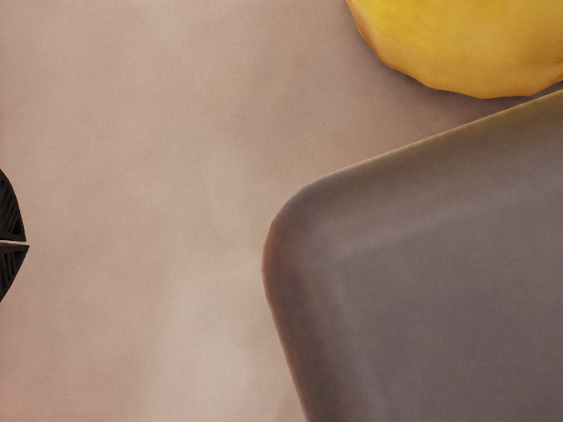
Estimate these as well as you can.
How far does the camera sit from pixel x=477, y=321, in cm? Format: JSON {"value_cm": 28.2}
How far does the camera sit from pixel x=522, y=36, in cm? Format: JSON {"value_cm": 41.0}
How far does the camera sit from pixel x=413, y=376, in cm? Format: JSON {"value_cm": 28.3}
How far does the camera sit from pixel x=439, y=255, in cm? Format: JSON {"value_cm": 28.8}
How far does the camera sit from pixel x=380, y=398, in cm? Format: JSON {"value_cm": 28.5}
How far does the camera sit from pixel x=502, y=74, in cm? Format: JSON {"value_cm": 47.4}
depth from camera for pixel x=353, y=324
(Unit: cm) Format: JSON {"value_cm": 29.1}
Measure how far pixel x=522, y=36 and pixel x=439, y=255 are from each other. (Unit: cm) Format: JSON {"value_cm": 19.4}
